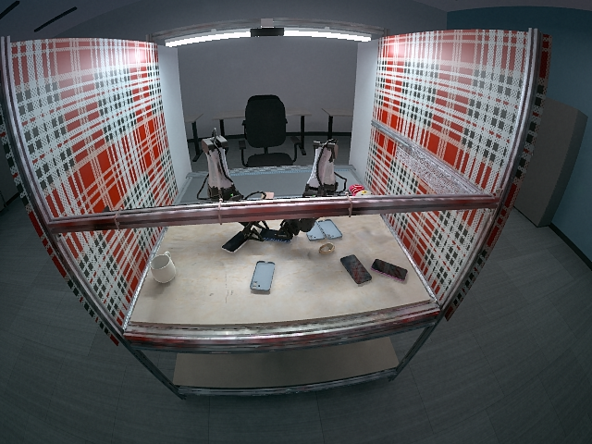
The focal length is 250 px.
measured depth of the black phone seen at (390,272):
37.2 in
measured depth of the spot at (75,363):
43.9 in
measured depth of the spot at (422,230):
39.9 in
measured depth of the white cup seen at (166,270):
33.9 in
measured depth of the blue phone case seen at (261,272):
37.6 in
